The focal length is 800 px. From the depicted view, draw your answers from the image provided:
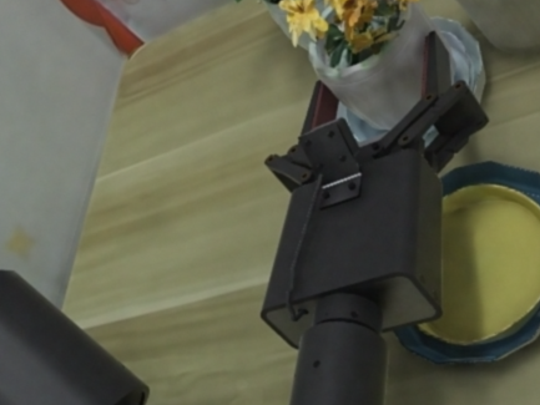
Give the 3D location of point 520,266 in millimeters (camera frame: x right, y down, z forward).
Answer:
(157, 40, 495)

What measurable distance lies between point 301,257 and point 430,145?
0.392 feet

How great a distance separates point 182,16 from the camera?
2.950 ft

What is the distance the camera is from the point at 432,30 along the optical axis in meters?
0.556

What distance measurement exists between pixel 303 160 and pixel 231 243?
17.6 centimetres

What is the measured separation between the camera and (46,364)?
0.378 m

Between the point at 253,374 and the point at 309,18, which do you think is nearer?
the point at 309,18

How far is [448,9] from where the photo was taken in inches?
25.54

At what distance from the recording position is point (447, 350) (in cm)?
50.5

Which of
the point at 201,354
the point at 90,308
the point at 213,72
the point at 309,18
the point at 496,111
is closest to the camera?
the point at 309,18

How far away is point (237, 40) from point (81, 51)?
19.7cm

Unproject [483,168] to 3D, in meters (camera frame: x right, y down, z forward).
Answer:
(0.144, -0.023, 0.533)

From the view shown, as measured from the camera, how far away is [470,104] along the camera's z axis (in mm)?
479

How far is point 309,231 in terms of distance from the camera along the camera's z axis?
18.29 inches

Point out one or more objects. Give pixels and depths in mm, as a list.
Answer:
- white pot [372,75]: 540 mm

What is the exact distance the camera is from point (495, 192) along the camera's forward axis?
1.712 ft

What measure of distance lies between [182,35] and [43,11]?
151mm

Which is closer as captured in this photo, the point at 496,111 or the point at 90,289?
the point at 496,111
